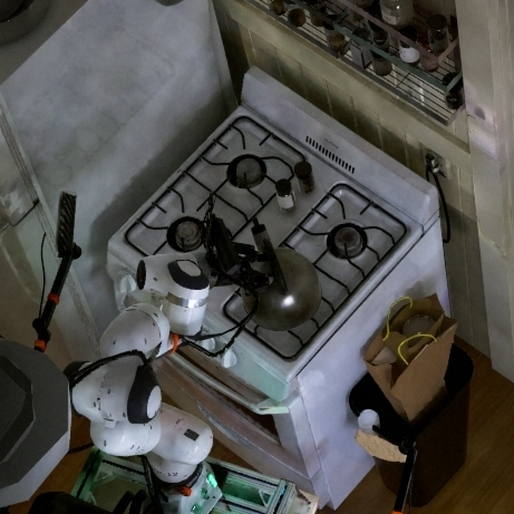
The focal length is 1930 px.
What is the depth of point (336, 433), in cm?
502.3
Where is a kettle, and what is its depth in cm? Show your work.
Pixel: (292, 301)
Edge pixels: (284, 330), (291, 248)
Span in pixels = sqrt((291 - 284)^2 + (330 - 248)^2) = 82 px
True span ≈ 19.7 cm
Distance from the camera = focal length * true span / span in pixels = 1930 * 19.7 / 82 = 463.7 cm
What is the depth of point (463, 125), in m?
4.421
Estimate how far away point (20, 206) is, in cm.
454.3
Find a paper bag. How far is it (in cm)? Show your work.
Pixel: (422, 387)
Edge pixels: (379, 385), (455, 329)
Span in pixels = sqrt((455 - 379)^2 + (385 - 329)^2) = 94 px
True span ≈ 23.8 cm
Distance from the camera = focal length * true span / span in pixels = 1930 * 23.8 / 94 = 488.7 cm
